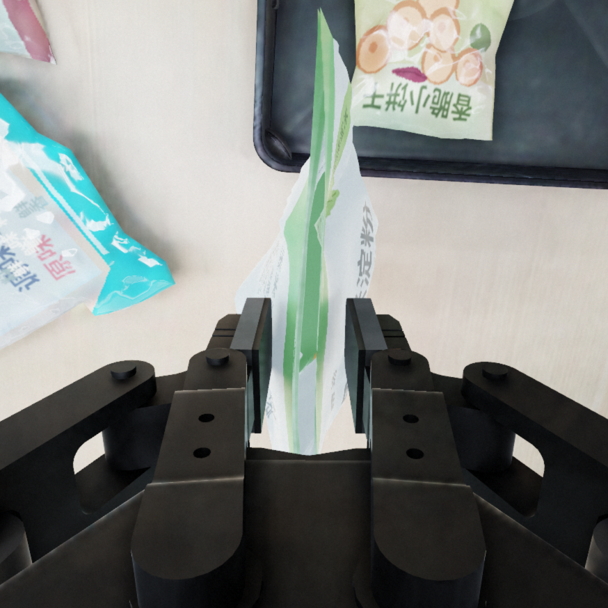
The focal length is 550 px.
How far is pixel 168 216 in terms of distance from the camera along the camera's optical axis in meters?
0.369

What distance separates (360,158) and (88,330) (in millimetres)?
228

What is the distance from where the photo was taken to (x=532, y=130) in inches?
13.60

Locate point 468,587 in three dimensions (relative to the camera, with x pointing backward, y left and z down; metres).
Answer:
(-0.056, -0.017, 0.029)

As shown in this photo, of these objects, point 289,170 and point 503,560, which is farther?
point 289,170

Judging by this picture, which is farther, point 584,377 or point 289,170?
point 584,377

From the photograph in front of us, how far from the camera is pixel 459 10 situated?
0.968 ft

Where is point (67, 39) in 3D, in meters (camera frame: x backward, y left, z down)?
(-0.330, 0.142, -0.159)

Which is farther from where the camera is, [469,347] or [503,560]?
[469,347]

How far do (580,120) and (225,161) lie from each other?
0.737ft

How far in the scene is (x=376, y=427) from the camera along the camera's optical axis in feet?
0.277

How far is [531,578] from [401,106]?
29.4 centimetres

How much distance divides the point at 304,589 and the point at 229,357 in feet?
0.196

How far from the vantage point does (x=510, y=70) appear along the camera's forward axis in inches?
13.13

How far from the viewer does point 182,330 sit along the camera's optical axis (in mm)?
399

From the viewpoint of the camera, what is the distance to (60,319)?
1.300ft

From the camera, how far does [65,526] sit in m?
0.096

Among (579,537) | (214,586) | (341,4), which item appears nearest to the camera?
(214,586)

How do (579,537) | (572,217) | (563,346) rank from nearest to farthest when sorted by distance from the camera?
1. (579,537)
2. (572,217)
3. (563,346)

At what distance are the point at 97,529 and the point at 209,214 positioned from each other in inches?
12.26

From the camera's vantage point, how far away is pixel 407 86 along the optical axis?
1.023 ft

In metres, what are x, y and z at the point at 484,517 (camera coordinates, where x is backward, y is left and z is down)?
(-0.075, -0.024, 0.029)

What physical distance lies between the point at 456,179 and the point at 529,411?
0.817 feet
